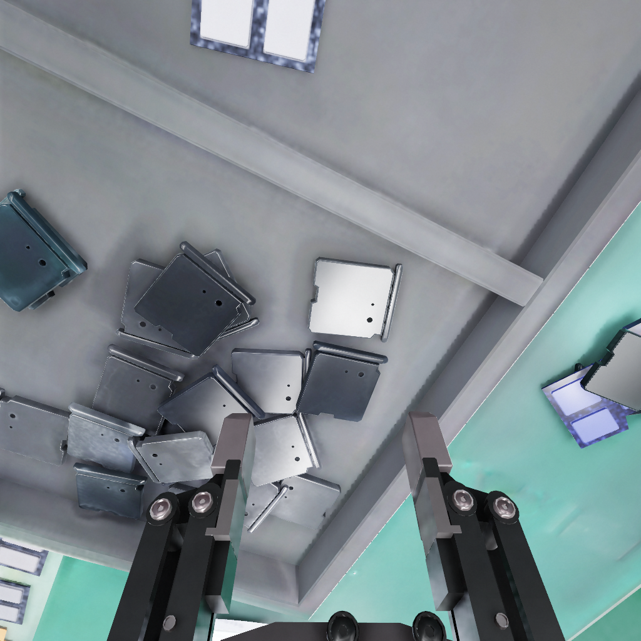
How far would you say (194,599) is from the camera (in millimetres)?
77

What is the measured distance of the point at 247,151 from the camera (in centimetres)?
13.5

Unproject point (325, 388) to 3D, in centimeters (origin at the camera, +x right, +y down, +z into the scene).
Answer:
(0.3, 3.5, 19.3)

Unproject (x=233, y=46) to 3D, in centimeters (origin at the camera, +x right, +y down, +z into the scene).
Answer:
(-3.3, -10.5, 14.1)

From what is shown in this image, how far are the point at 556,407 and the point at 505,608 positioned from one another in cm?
15.6

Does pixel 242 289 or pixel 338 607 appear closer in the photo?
pixel 242 289

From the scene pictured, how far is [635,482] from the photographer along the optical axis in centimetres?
24.4

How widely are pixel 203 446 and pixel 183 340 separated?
0.061 m

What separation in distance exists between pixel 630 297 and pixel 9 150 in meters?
0.301

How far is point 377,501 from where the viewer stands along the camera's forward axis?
0.203 metres

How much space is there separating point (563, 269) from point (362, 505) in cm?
16.2

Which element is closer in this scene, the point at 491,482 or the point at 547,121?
the point at 547,121

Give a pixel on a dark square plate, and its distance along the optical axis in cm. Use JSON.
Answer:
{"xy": [14, 266], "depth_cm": 16.5}

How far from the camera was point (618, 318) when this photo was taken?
0.198m

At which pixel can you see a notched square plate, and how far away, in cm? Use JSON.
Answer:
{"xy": [343, 312], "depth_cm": 18.0}

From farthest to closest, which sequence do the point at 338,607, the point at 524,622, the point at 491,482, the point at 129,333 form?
1. the point at 338,607
2. the point at 491,482
3. the point at 129,333
4. the point at 524,622

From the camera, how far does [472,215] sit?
0.548 ft

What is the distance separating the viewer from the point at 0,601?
285 millimetres

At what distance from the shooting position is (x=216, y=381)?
186 millimetres
